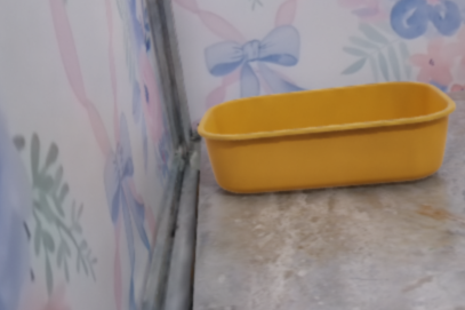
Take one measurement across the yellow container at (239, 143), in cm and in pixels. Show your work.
True span ≈ 22.0 cm
Opposite edges: (206, 147), (447, 127)
Apparent span = √((447 - 206)² + (147 - 127)²) = 242 px
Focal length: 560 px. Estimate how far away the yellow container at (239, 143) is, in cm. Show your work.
Distance = focal length · true span / apparent span = 560 · 22.0 / 242 = 50.9 cm
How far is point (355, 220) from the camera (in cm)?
47.2
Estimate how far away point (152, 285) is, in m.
0.497
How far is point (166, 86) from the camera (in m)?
0.832
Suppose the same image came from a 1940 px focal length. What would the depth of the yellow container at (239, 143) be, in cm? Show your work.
Distance = focal length · true span / apparent span = 1940 · 22.0 / 242 = 176.4 cm
